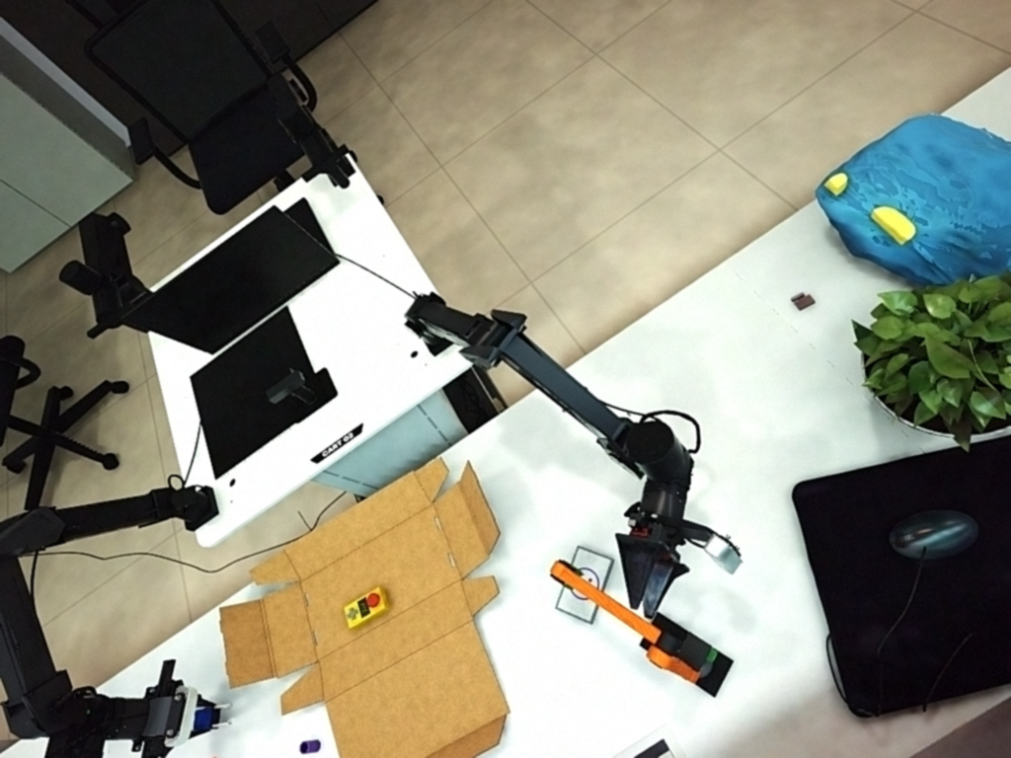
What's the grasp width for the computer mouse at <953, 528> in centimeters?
approximately 5.9 centimetres
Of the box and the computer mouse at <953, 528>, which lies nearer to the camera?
the computer mouse
